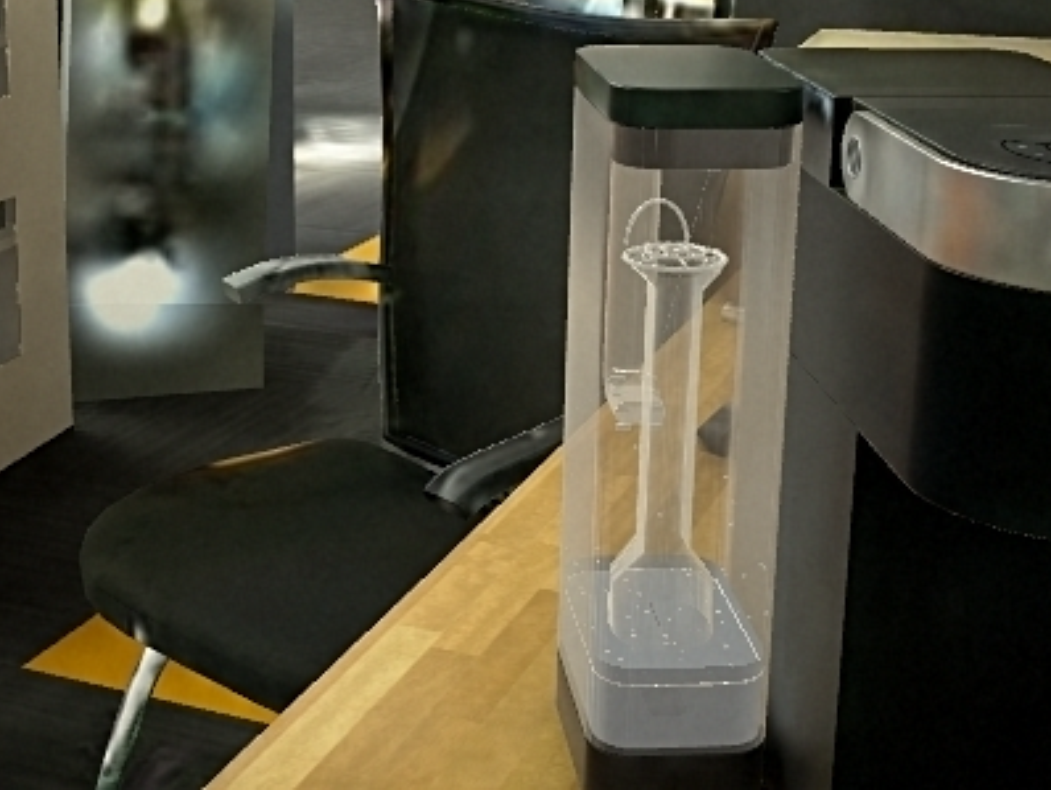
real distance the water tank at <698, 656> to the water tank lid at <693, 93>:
23.2 cm
